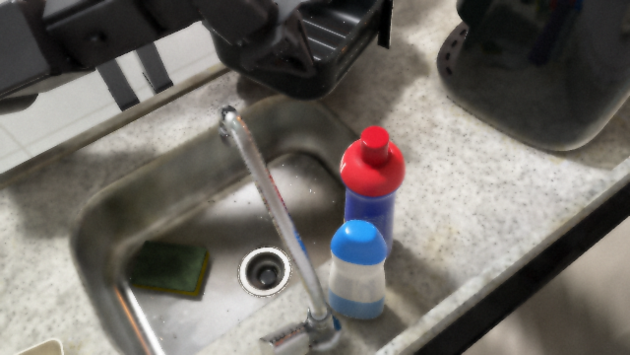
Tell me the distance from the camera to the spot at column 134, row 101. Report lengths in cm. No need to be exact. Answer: about 117 centimetres
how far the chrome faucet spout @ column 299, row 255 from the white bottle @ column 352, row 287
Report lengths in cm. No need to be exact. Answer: about 9 centimetres
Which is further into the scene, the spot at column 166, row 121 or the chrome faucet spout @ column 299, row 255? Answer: the spot at column 166, row 121
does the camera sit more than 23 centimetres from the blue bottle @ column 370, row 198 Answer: yes
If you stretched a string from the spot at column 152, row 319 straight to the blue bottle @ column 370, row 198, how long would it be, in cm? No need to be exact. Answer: about 46 centimetres
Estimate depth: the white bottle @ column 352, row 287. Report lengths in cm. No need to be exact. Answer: about 49 centimetres
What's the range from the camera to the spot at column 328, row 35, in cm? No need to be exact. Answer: about 78 centimetres
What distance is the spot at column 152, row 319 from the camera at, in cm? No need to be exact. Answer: about 73 centimetres
